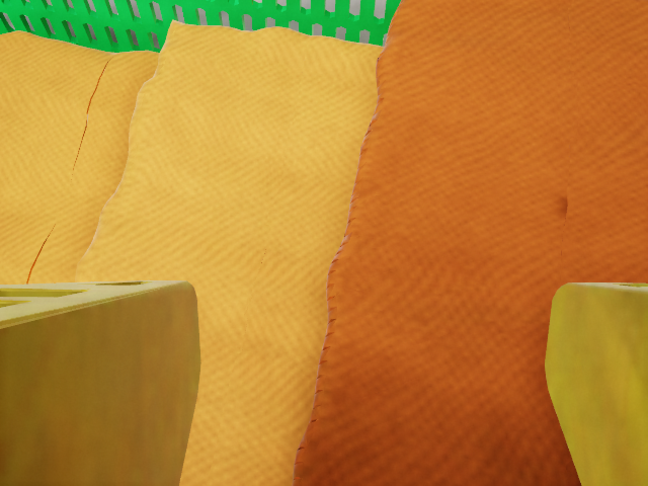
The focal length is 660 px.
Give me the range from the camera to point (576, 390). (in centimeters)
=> That's 7.8 cm.
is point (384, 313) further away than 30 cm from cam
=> no
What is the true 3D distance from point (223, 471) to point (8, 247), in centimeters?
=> The distance is about 8.8 cm.
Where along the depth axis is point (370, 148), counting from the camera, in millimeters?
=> 132 mm.
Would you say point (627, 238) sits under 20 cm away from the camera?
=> yes
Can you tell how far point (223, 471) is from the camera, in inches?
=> Its depth is about 5.3 in.
